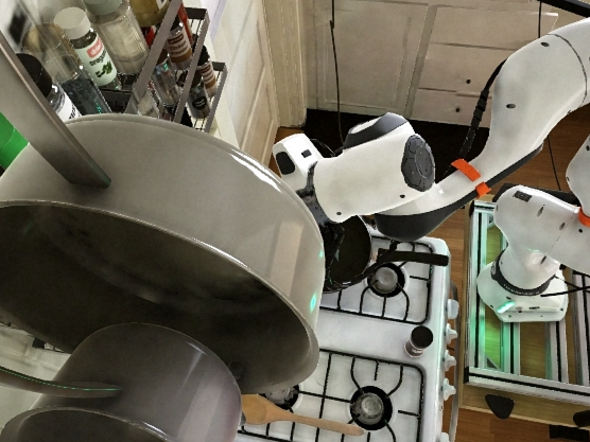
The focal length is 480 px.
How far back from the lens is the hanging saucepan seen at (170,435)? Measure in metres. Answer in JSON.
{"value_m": 0.294}

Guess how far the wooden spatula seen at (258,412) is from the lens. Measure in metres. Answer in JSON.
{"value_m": 1.107}

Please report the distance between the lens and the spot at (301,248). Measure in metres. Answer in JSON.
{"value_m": 0.290}

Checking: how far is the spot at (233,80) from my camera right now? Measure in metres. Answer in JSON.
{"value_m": 1.727}

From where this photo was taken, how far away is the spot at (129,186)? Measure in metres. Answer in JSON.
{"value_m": 0.241}

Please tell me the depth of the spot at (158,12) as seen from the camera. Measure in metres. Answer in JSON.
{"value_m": 0.685}

